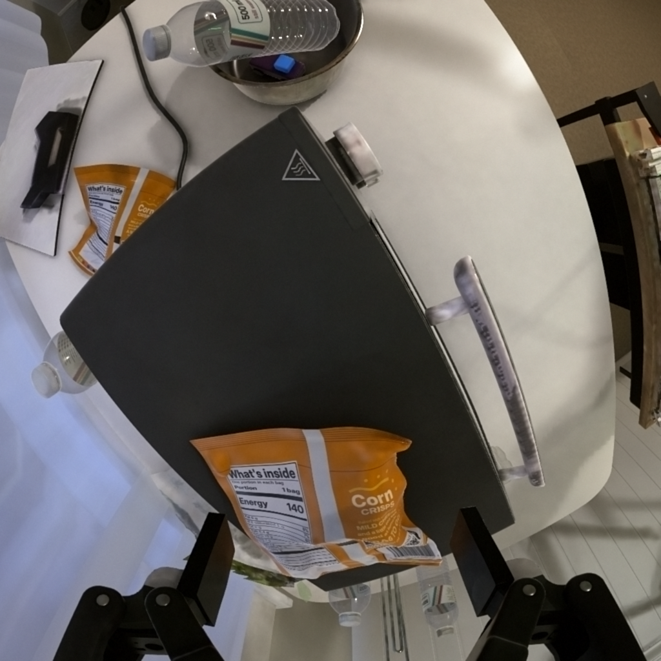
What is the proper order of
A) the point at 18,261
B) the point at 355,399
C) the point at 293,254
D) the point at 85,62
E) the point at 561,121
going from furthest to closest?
the point at 561,121
the point at 18,261
the point at 85,62
the point at 355,399
the point at 293,254

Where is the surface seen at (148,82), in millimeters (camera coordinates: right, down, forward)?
(-223, -304, 277)

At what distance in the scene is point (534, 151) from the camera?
303 millimetres

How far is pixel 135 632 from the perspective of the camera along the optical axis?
0.171 feet

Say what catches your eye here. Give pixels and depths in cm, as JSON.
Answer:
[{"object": "water bottle", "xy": [439, 604], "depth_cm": 40.6}, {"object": "orange snack pack", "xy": [302, 519], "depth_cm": 17.1}, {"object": "metal wire stand", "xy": [399, 616], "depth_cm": 34.8}]

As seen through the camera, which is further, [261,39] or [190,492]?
[190,492]

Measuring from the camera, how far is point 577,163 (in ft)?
3.021

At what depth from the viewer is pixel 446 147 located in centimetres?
31.1

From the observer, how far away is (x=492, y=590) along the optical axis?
67 millimetres

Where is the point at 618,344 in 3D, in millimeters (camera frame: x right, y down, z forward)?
(1406, 68, 1171)

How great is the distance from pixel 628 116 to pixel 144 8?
1772 mm

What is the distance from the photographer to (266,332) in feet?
0.558

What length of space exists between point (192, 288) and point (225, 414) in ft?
0.259

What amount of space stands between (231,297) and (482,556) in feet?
0.518

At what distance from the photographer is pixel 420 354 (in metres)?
0.173

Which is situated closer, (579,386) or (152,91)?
(152,91)

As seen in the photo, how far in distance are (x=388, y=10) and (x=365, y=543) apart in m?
0.516

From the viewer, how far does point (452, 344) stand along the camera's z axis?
0.389m
